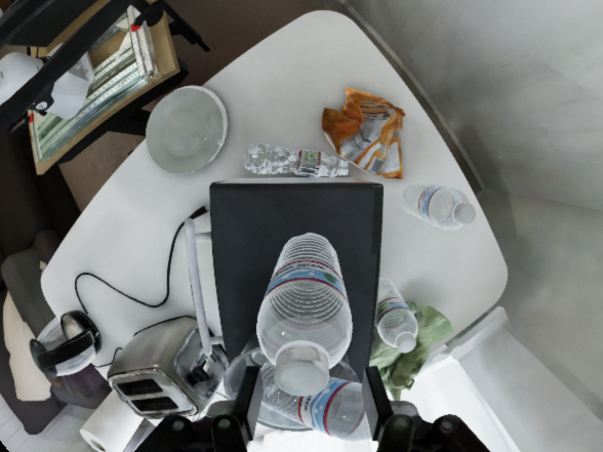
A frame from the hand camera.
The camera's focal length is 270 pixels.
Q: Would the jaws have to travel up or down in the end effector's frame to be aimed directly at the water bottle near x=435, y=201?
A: up
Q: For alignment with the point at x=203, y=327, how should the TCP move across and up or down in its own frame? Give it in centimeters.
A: 14.5 left; 9.4 down
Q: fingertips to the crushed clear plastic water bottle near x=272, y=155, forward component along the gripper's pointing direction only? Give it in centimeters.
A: 33.4
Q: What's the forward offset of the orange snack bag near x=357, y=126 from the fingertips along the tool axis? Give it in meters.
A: 0.321
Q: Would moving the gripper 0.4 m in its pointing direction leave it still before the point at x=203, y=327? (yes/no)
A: No
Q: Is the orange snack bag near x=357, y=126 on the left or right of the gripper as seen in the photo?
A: right
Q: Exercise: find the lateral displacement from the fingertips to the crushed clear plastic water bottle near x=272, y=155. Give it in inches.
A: 2.6 left
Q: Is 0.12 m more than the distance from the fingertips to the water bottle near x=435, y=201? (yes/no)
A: No
